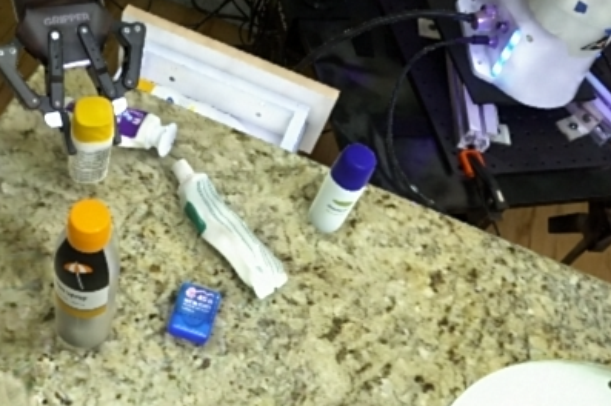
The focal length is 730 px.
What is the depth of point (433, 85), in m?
1.063
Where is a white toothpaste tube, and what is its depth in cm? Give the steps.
Position in the image: (248, 245)
Edge pixels: (182, 179), (275, 289)
Apparent span = sqrt((275 - 182)^2 + (289 - 179)^2) = 144 px
Real span ≈ 14.4 cm
Depth = focal length * real span / apparent span = 730 * 14.4 / 144 = 73.0 cm
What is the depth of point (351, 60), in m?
1.081
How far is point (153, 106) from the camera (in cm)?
82.8
